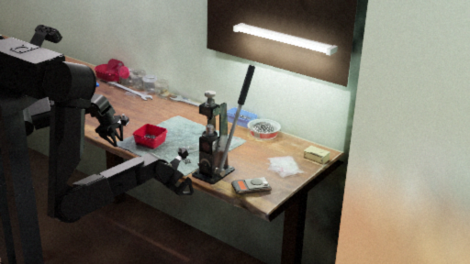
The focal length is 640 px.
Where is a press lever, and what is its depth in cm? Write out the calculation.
Position in the image: (241, 99)
Edges: (219, 175), (253, 66)
Apparent span = sqrt((253 - 219)^2 + (175 - 66)^2) = 114 px
Actual span ≈ 44.0 cm
Depth = focal length * actual span / apparent span = 640 * 44.0 / 114 = 247.0 cm
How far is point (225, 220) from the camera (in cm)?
331.4
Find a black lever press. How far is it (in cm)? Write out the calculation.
Position in the image: (207, 108)
Edges: (212, 184), (220, 104)
Apparent span = sqrt((220 - 212)^2 + (184 - 104)^2) = 80 px
Actual span ≈ 31.4 cm
Depth = focal length * actual span / apparent span = 640 * 31.4 / 80 = 251.2 cm
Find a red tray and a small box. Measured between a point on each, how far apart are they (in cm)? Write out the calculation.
Red tray: pixel (140, 132), depth ≈ 274.0 cm
Small box: pixel (317, 159), depth ≈ 262.5 cm
Offset in the image plane ≈ 75.1 cm
Depth offset = 274.0 - 262.5 = 11.5 cm
Total distance = sqrt(offset in the image plane^2 + depth offset^2) = sqrt(75.1^2 + 11.5^2) = 76.0 cm
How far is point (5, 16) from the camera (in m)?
3.91
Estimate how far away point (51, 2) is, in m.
3.59
